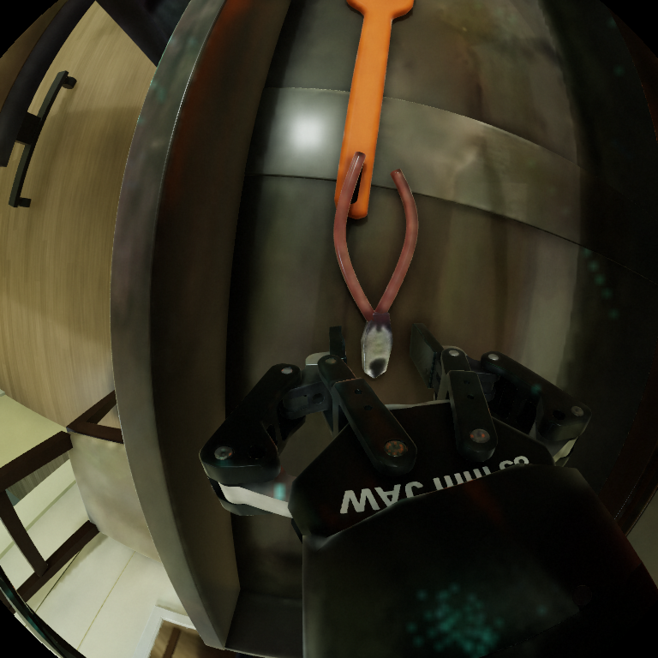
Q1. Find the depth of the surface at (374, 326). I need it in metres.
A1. The camera is 0.164 m from the surface at (374, 326).

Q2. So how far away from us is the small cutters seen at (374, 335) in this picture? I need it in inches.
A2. Its depth is about 6.5 in.

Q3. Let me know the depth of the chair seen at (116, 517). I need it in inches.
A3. The depth is 19.2 in.

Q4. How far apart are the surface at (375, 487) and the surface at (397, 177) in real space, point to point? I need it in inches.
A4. About 6.1 in.

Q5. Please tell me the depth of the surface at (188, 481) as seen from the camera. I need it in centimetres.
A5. Its depth is about 12.6 cm.

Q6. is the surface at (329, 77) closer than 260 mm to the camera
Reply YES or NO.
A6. YES

